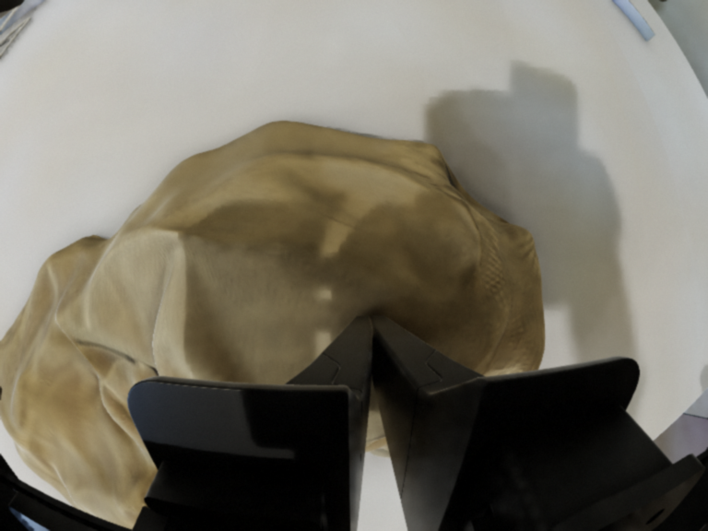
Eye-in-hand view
The spot at pixel column 619, row 210 appears at a camera distance of 217 mm.
The spot at pixel column 621, row 73 appears at a camera distance of 245 mm.
The spot at pixel column 30, row 64 appears at a camera distance of 184 mm.
The spot at pixel column 548, row 322 appears at a camera distance of 197 mm.
The spot at pixel column 112, row 144 appears at a camera distance of 184 mm.
